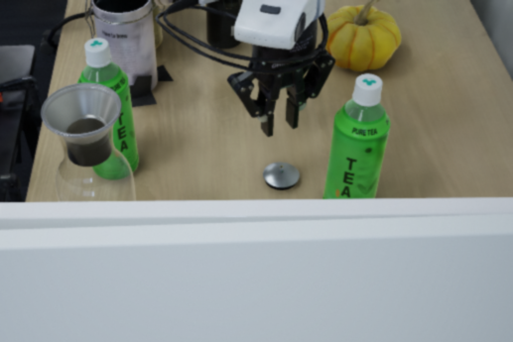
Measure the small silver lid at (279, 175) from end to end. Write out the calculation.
True size ≈ 5.1 cm
Endpoints: (262, 175), (299, 175)
Size in the image = 299 - 262 = 37 px
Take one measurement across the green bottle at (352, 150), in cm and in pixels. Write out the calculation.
True size ≈ 6.4 cm
Endpoints: (330, 147), (383, 155)
Size in the image = √((383 - 330)² + (155 - 147)²) = 54 px
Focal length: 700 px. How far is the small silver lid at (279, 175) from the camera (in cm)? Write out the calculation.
Depth = focal length · true size / size in the image = 700 · 5.1 / 37 = 96.5 cm
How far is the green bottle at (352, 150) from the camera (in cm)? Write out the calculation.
Depth = focal length · true size / size in the image = 700 · 6.4 / 54 = 83.0 cm
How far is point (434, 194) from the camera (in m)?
0.963
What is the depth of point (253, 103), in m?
0.854
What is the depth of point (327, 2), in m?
1.306
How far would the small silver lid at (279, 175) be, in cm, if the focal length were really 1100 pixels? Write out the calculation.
Depth = focal length · true size / size in the image = 1100 · 5.1 / 37 = 151.6 cm
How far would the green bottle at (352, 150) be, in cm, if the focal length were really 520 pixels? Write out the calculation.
Depth = focal length · true size / size in the image = 520 · 6.4 / 54 = 61.6 cm
